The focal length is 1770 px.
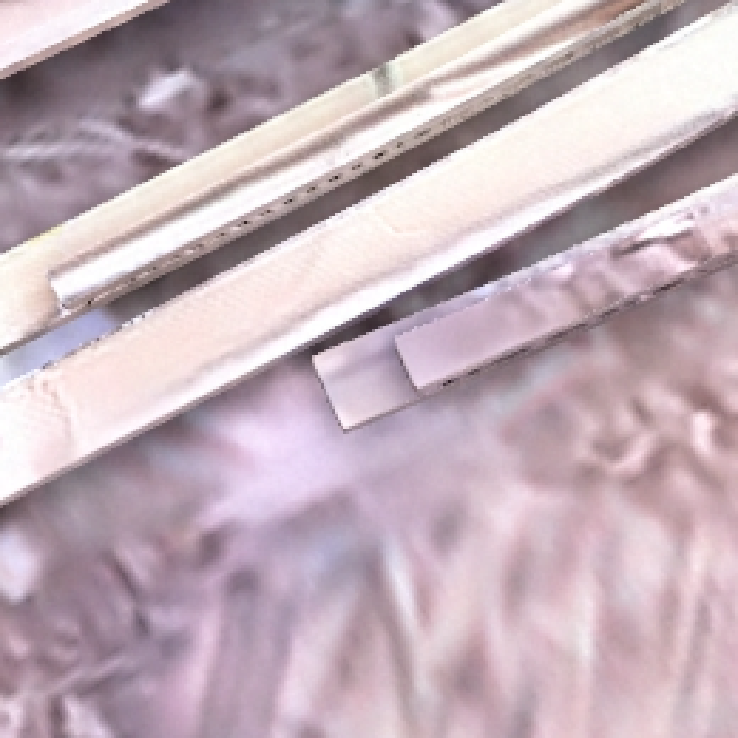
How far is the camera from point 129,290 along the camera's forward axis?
0.435 metres

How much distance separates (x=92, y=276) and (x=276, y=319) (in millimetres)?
46

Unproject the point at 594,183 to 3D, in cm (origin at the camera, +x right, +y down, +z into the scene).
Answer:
(5.4, -4.4, 43.1)

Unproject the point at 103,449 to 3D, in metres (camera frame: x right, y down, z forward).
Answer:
(-0.063, 0.019, 0.416)

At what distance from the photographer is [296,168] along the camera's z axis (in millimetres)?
433

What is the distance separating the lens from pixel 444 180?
43.3 cm

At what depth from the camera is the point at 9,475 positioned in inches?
16.26

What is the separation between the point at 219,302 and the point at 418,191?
0.181 ft

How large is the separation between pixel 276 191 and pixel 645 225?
89mm

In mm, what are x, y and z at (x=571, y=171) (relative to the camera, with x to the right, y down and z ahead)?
(49, -47, 433)

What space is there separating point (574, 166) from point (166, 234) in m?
0.100

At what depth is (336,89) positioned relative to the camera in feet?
1.464

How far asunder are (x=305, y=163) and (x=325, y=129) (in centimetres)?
1.0

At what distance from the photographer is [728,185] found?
1.425 ft

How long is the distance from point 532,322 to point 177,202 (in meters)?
0.090

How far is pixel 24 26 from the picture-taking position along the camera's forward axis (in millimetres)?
450

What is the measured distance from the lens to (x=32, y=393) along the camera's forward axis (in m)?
0.419

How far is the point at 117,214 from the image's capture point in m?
0.437
